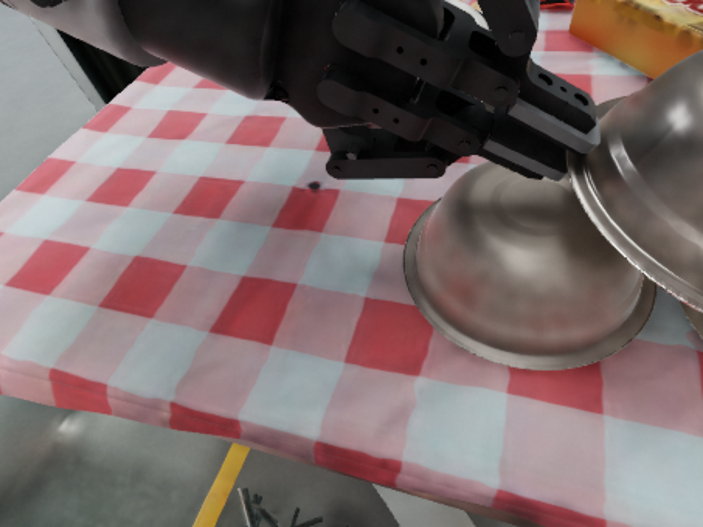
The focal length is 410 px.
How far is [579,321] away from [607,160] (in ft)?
0.235

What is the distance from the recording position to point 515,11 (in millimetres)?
124

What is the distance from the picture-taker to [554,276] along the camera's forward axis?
0.170 m

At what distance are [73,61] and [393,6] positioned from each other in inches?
28.42

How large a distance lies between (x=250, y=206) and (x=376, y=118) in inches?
5.91

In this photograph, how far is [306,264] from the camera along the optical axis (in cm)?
25.0

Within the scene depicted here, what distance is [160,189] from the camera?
317mm

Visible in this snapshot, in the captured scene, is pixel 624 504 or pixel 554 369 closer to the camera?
pixel 624 504

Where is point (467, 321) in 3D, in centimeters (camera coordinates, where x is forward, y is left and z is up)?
(19.7, -5.8, -2.9)

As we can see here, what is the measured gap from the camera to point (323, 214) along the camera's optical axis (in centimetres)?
27.4

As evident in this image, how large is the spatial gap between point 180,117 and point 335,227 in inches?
8.46

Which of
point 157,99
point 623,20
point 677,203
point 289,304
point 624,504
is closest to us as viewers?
point 677,203

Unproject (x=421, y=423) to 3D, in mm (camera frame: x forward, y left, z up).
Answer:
(182, -32, -73)

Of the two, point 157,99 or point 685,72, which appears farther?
point 157,99

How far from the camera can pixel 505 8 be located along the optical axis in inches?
4.90

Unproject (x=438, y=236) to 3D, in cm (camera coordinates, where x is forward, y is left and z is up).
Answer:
(20.5, -4.5, 1.4)

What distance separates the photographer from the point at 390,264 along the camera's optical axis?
240mm

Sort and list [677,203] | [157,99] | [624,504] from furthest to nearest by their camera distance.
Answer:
[157,99], [624,504], [677,203]

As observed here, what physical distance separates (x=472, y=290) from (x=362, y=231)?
0.092 m

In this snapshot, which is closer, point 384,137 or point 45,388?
point 384,137

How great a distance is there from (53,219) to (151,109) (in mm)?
143

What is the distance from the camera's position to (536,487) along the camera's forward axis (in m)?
0.160

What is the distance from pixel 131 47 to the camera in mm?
155
